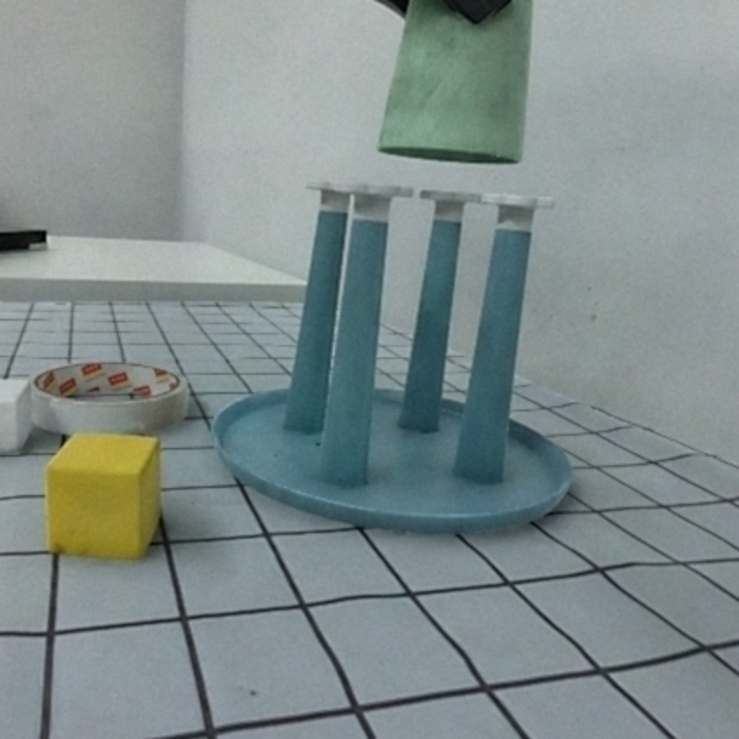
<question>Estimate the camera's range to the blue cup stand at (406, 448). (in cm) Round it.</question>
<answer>About 36 cm.</answer>
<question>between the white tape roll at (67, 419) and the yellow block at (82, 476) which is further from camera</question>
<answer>The white tape roll.</answer>
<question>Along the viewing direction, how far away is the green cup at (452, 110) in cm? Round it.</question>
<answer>About 33 cm.</answer>
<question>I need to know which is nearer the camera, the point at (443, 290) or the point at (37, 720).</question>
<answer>The point at (37, 720).</answer>
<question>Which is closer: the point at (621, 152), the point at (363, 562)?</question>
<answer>The point at (363, 562).</answer>
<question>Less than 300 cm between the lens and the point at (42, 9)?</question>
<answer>Yes.</answer>
